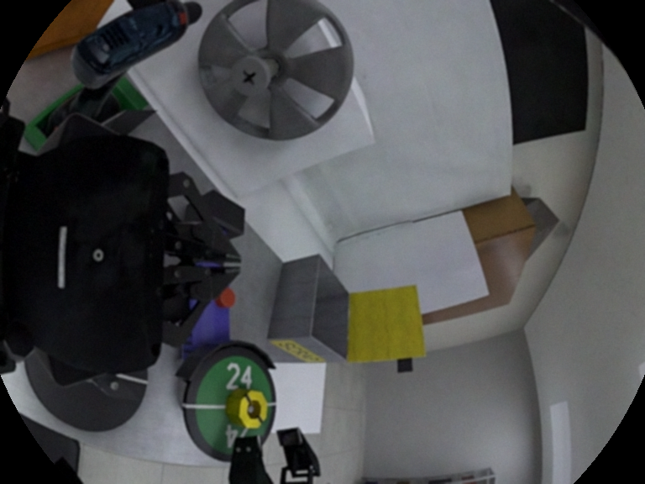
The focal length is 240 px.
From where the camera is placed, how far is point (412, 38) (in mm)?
555

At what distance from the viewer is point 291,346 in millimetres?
451

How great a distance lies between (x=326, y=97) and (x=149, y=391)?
22.23 inches

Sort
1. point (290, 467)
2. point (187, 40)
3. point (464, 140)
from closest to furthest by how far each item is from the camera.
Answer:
point (290, 467)
point (187, 40)
point (464, 140)

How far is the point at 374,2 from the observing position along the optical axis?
0.479 metres

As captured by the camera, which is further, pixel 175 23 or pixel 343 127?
pixel 343 127

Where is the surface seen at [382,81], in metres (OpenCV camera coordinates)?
(0.210, -0.562, 0.692)

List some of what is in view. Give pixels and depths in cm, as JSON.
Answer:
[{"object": "nut", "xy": [236, 409], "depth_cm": 18.7}, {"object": "bin", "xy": [309, 294], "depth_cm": 45.9}]

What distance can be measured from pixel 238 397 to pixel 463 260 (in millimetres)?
966

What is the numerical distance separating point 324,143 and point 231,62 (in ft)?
0.886

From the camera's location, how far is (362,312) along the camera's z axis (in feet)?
1.923

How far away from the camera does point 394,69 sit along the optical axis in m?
0.653

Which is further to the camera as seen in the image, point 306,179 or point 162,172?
point 306,179

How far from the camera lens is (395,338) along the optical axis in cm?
51.1

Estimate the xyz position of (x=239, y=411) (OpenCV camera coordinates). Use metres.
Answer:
(-0.081, 0.166, 0.185)

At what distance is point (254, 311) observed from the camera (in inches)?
15.74

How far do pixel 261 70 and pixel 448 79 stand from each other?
74.1cm

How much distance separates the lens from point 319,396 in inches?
30.34
